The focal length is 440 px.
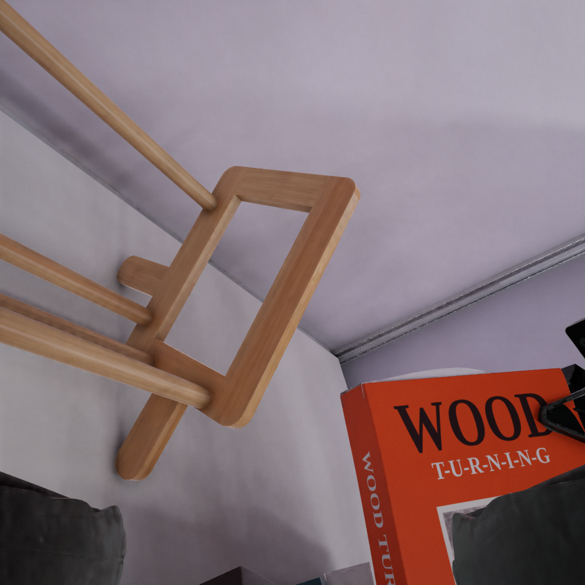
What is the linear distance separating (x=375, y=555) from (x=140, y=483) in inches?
7.19

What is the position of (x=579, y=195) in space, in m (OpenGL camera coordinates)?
(0.495, 0.168, -0.756)

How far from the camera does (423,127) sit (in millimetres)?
560

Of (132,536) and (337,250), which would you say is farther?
(337,250)

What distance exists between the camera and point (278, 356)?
304mm

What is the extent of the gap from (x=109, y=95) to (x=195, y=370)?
30.4 centimetres

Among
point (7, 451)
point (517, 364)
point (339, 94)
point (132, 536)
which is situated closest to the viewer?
point (7, 451)

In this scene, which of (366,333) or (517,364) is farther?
(366,333)

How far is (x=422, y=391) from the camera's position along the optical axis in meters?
0.320

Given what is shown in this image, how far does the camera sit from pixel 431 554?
0.895 ft

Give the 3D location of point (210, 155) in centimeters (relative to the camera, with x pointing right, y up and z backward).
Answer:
(-9.9, 16.4, -52.6)

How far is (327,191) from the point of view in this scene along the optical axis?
33.9 cm

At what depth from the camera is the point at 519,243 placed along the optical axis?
837 millimetres

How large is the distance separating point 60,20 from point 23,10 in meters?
0.028

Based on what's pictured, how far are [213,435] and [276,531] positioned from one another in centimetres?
12.7

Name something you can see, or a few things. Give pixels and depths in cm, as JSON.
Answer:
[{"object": "wooden shelf", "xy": [299, 281], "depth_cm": 31.5}]

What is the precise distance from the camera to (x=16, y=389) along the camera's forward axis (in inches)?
11.32

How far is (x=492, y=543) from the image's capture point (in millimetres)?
79
